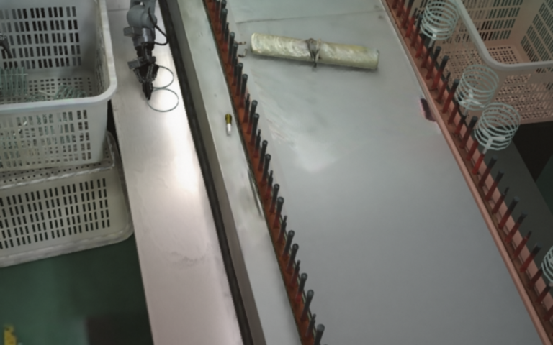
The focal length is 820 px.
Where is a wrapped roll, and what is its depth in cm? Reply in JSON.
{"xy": [261, 44], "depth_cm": 278.6}
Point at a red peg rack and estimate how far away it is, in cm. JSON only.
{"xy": [485, 200], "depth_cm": 253.9}
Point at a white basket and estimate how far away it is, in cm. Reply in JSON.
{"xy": [114, 190], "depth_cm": 316.0}
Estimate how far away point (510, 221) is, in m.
2.502
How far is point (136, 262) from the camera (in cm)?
329.6
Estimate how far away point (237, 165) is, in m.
2.546
